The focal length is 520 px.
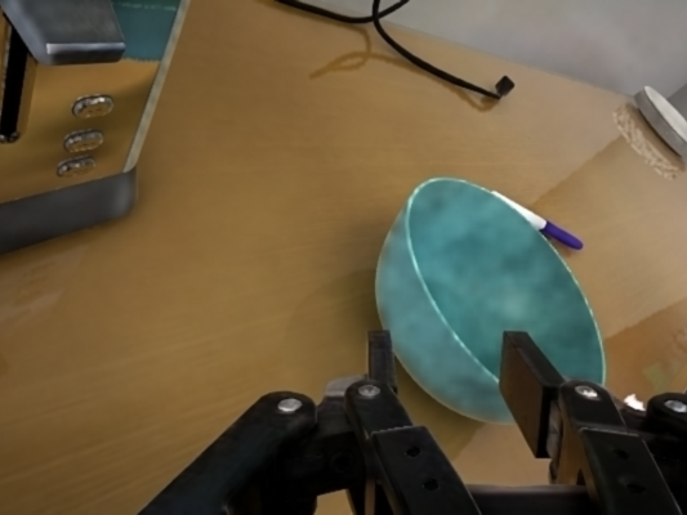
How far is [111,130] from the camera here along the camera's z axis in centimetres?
22.9

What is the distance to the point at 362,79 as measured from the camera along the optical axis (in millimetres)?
527

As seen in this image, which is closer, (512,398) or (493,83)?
(512,398)

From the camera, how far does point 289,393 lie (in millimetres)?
122

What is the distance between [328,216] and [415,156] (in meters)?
0.162

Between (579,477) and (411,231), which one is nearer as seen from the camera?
(579,477)

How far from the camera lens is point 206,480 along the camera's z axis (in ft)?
0.306

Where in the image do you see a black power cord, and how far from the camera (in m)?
(505, 80), 0.718 m

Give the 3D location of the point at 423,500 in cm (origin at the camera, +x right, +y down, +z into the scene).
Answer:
(1.3, 3.8, 8.2)

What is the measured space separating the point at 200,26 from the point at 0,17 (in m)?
0.285

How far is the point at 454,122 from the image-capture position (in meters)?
0.596

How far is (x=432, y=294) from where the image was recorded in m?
0.387

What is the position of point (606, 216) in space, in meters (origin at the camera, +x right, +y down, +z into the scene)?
(0.367, -0.057, 0.716)

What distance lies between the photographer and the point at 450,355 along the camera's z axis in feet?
0.879

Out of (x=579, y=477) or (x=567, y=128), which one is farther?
(x=567, y=128)

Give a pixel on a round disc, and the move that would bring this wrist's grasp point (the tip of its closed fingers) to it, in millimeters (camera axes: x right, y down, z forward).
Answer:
(677, 121), offset (850, -392, 1176)

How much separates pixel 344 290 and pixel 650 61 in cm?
135.6

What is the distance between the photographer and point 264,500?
121mm

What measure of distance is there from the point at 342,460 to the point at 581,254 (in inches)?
21.66
